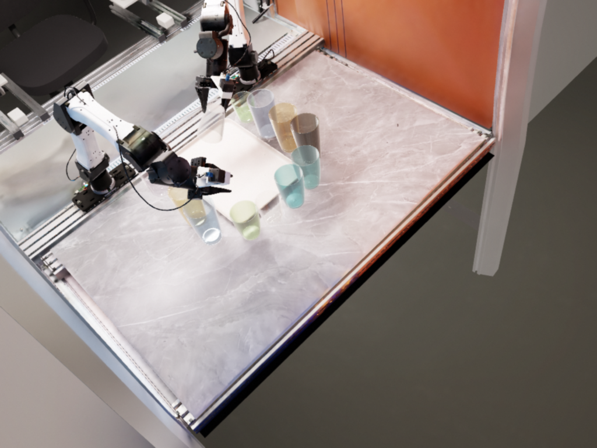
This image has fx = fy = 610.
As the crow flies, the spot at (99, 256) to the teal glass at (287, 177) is 0.58 metres.
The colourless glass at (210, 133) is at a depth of 1.76 metres.
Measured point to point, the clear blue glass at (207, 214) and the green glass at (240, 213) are 0.12 metres apart.
